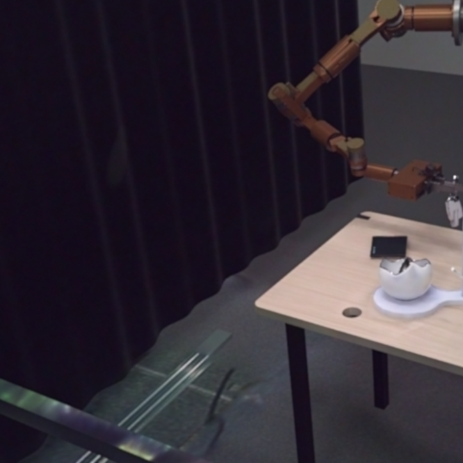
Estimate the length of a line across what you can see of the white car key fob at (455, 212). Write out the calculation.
True size: about 8.6 cm
Opposite edges: (450, 194), (458, 224)
Size in pixels = sqrt((458 - 450)^2 + (224 - 194)^2) = 31 px
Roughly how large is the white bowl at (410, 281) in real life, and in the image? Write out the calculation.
True size: about 13.1 cm
Opposite edges: (378, 278), (432, 278)
Size in pixels = 432 - 378 = 54 px
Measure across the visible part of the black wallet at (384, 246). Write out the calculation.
True size: about 9.8 cm
Opposite edges: (370, 246), (406, 246)
Size in pixels = 406 - 370 = 36 px
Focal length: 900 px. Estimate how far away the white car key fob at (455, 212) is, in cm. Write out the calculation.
Depth = focal length * true size / size in pixels = 900 * 8.6 / 31 = 249.7 cm
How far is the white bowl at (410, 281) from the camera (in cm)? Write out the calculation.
Depth = focal length * true size / size in pixels = 900 * 13.1 / 54 = 218.3 cm
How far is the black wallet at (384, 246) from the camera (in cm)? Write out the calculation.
Depth = focal length * true size / size in pixels = 900 * 9.8 / 36 = 245.0 cm
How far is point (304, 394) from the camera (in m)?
2.437
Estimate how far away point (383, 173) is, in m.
2.456
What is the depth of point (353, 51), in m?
2.664
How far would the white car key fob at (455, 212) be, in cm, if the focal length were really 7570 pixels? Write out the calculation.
Depth = focal length * true size / size in pixels = 7570 * 8.6 / 31 = 2100.1 cm
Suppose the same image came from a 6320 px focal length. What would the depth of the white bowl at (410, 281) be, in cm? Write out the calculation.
Depth = focal length * true size / size in pixels = 6320 * 13.1 / 54 = 1533.2 cm
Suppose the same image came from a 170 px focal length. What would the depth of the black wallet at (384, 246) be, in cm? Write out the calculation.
Depth = focal length * true size / size in pixels = 170 * 9.8 / 36 = 46.3 cm
